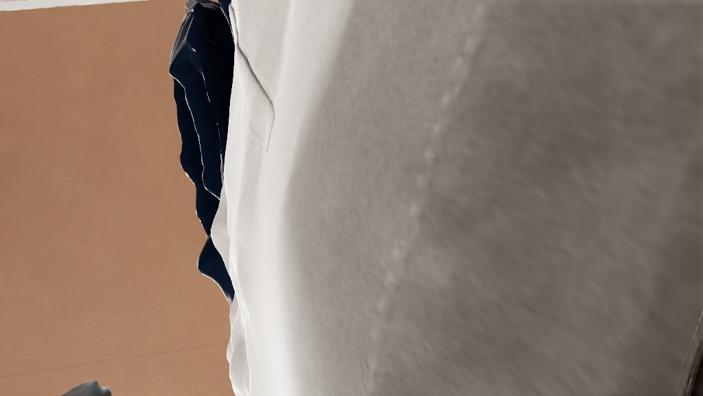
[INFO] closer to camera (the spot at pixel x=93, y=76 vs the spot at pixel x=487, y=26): The spot at pixel x=487, y=26.
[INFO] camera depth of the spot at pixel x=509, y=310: 6.2 centimetres.
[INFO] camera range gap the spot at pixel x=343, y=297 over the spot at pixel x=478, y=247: 2.4 centimetres.
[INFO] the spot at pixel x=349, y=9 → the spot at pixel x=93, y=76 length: 78.8 centimetres.
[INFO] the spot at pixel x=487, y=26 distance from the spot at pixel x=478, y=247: 2.0 centimetres.
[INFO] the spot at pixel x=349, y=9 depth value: 10.2 centimetres.
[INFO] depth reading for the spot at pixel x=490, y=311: 6.3 centimetres.
